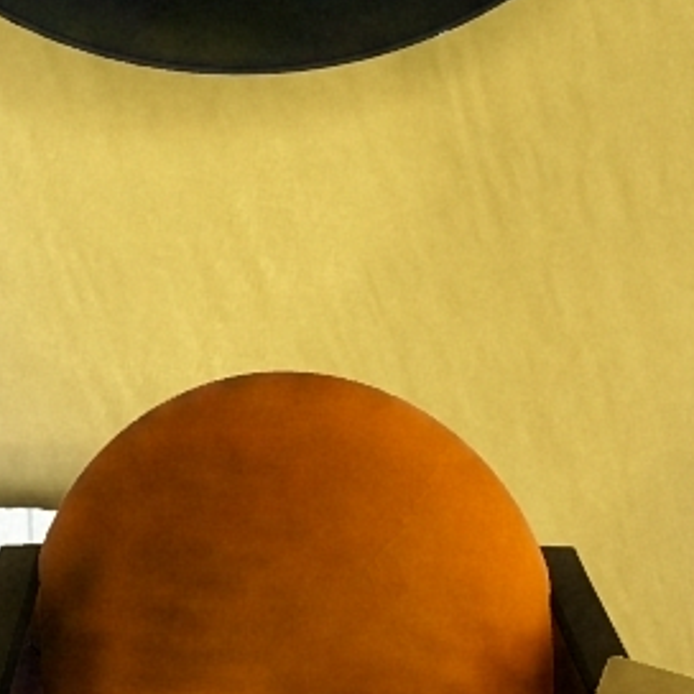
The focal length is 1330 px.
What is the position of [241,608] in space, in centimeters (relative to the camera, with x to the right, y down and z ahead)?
(-1.2, 3.0, 15.5)

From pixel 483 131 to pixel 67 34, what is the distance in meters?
0.113

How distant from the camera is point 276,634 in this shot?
0.154 m

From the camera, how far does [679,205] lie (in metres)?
0.312

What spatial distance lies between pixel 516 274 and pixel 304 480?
165 mm

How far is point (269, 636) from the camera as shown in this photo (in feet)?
0.505

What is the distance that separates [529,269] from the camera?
31.6 cm

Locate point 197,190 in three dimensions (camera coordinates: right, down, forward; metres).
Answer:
(-0.034, -0.036, 0.302)

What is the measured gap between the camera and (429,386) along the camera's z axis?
327 mm

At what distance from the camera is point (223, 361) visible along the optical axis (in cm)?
32.0

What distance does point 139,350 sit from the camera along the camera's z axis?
317mm

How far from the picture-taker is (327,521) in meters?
0.158
